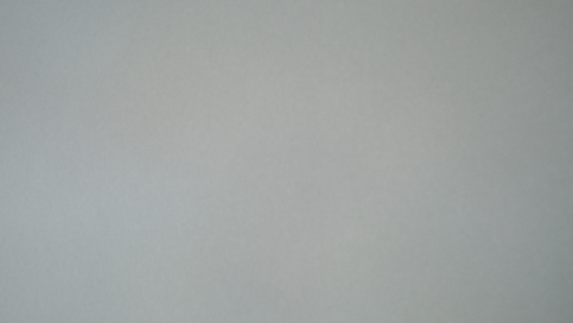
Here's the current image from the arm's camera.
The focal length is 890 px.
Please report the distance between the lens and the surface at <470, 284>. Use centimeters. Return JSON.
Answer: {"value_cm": 19.3}
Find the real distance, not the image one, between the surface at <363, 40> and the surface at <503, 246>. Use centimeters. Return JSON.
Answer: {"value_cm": 6.4}
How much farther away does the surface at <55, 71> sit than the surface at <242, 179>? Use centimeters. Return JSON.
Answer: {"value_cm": 7.3}
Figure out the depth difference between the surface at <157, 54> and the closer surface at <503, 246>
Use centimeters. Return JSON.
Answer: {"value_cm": 8.9}
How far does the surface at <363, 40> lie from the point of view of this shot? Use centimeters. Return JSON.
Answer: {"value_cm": 22.2}
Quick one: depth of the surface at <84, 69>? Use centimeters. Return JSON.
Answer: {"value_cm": 30.4}
